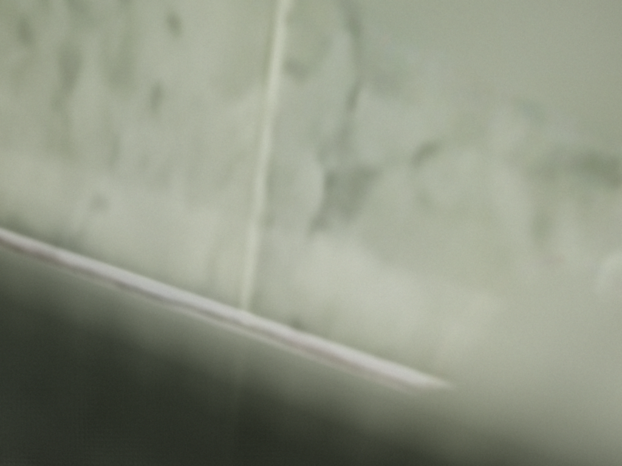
Pixel <571, 136> — depth, in cm?
=> Approx. 21.3 centimetres
Pixel <598, 411> — depth, in cm?
=> Approx. 24.6 centimetres
Pixel <132, 82> — depth, in cm?
=> Approx. 25.9 centimetres
Pixel <582, 279> — depth, in cm?
=> Approx. 22.9 centimetres
Pixel <355, 418> — depth, in cm?
=> Approx. 28.5 centimetres
Pixel <20, 408> — depth, in cm?
=> Approx. 35.7 centimetres
What is the distance between the camera and pixel <460, 11>, in cm?
=> Approx. 21.0 centimetres
How much distance lies between pixel <598, 411> and pixel <582, 279>, point to point, in cm?
=> Approx. 5.2 centimetres
